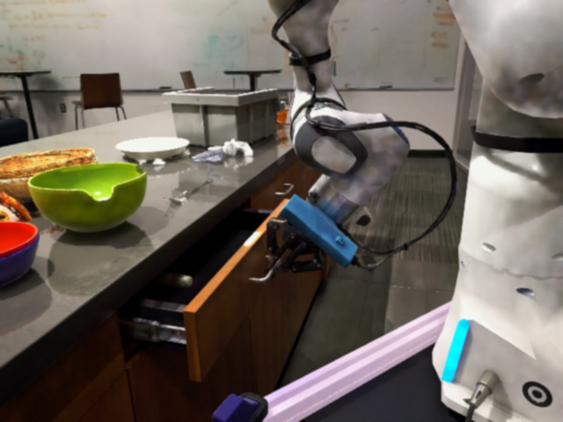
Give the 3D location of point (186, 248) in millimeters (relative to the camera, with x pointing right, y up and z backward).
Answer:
(-167, -65, -765)

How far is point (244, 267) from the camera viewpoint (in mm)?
765

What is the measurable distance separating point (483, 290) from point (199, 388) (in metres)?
0.686

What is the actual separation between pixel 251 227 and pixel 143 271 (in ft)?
1.435

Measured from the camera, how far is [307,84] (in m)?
0.720

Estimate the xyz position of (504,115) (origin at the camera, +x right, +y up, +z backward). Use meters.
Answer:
(0.211, 0.090, -0.414)

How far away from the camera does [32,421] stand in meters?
0.492

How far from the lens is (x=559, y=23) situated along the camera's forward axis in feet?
0.866

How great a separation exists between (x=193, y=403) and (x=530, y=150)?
2.615 feet

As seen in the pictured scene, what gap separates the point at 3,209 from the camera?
726 millimetres

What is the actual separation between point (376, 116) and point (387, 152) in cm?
5.8

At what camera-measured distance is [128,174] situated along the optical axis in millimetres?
835

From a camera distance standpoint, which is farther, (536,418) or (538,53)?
(536,418)

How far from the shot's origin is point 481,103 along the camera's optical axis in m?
0.440

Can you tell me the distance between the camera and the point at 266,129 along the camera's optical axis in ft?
4.990

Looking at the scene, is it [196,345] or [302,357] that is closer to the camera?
[196,345]

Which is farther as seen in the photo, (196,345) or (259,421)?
(196,345)

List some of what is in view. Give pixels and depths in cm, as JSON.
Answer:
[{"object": "green bowl", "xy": [81, 199], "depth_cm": 66.9}, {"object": "wicker basket", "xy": [51, 157], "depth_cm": 105.0}, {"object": "gray storage bin", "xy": [223, 114], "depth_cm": 133.7}, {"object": "blue bowl", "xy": [10, 270], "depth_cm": 55.8}]
